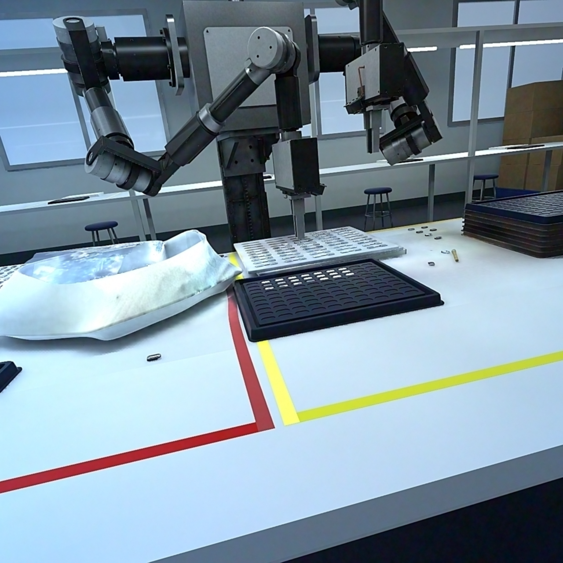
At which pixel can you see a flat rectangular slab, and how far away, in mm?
(258,260), 681 mm

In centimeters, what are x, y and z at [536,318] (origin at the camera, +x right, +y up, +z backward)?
(29.0, -4.2, -41.8)

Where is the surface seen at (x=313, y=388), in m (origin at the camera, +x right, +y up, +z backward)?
(0.029, -0.098, -0.337)

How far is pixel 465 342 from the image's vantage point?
1.265 feet

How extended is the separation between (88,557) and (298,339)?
0.881ft

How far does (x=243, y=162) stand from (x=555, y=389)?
1073mm

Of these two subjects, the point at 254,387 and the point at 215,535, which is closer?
the point at 215,535

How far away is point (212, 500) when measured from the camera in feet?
0.779

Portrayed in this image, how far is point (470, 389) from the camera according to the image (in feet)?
1.033

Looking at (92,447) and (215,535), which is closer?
(215,535)

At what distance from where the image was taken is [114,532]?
0.223 meters

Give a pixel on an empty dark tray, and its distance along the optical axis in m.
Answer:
(540, 208), 0.655 m

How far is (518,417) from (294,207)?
48.5cm

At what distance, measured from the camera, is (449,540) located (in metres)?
0.922

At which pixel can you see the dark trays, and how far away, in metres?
(477,229), 0.738 metres

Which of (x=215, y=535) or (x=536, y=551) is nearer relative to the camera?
(x=215, y=535)

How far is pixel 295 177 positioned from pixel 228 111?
0.173 m

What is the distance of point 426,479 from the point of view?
0.236 m

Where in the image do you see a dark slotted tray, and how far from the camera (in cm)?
[383,291], 50.7 cm

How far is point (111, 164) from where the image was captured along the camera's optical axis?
0.668m

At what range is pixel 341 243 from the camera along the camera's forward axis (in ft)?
2.413
